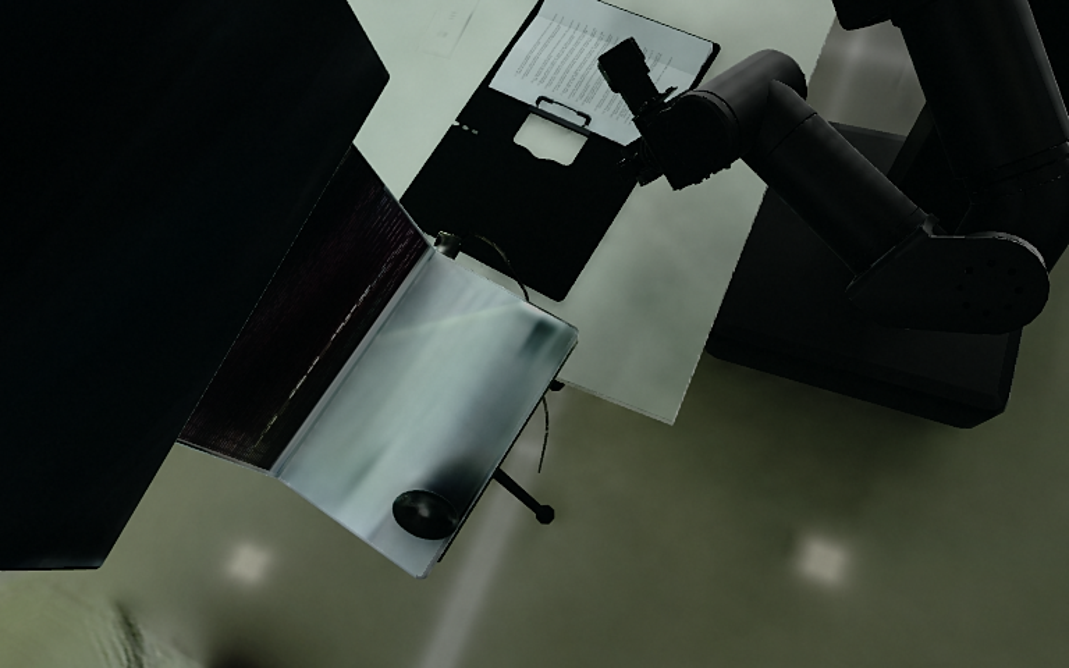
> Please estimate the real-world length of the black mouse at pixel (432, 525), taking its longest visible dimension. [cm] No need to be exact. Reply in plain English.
The maximum extent of the black mouse at pixel (432, 525) is roughly 8 cm.
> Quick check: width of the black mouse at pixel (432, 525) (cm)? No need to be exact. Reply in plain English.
The real-world width of the black mouse at pixel (432, 525) is close to 5 cm.
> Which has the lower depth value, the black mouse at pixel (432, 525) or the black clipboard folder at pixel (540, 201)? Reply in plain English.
Between the black mouse at pixel (432, 525) and the black clipboard folder at pixel (540, 201), the lens is nearest to the black mouse.
